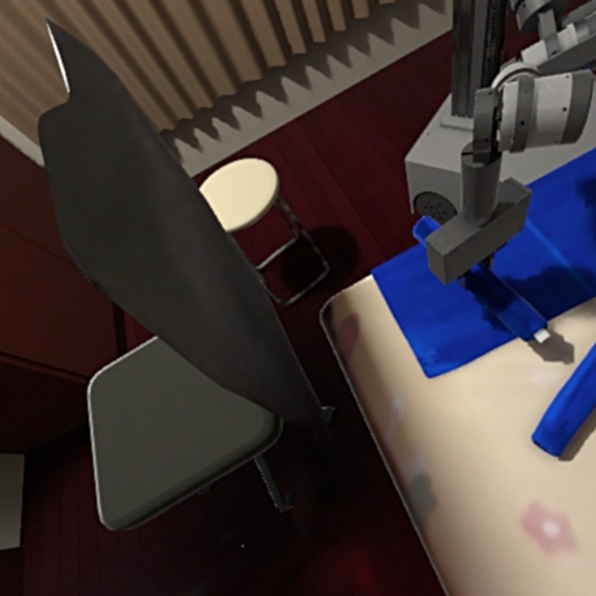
Of the stool at <241, 193> and the dark grey chair at <228, 368>, the lower depth value goes to the dark grey chair.
Along the camera's viewing axis, the rolled blue towel at <531, 322> is 463 mm out.
distance from the dark grey chair at <228, 368> to the rolled blue towel at <531, 322> is roughly 465 mm
